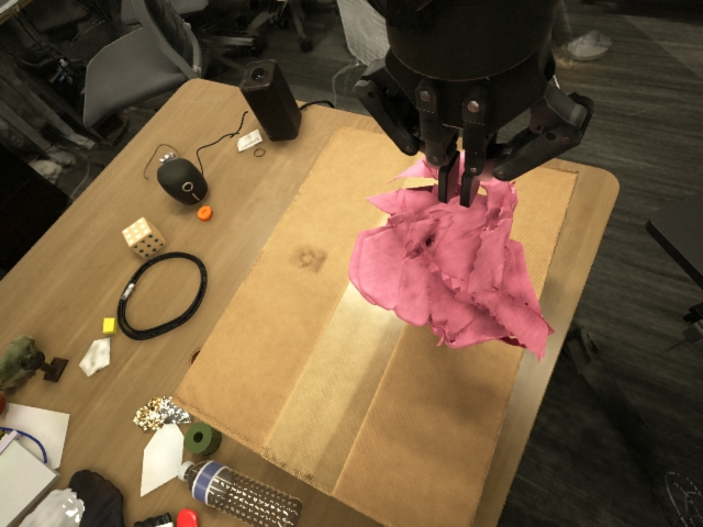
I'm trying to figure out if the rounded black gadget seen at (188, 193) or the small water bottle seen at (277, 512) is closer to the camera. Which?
Going with the small water bottle.

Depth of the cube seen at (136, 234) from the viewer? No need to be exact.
Somewhere near 93 centimeters.

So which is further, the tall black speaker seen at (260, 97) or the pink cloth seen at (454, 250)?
The tall black speaker is further away.

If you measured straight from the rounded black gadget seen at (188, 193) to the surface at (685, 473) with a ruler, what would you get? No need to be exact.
Estimated: 150 centimeters.

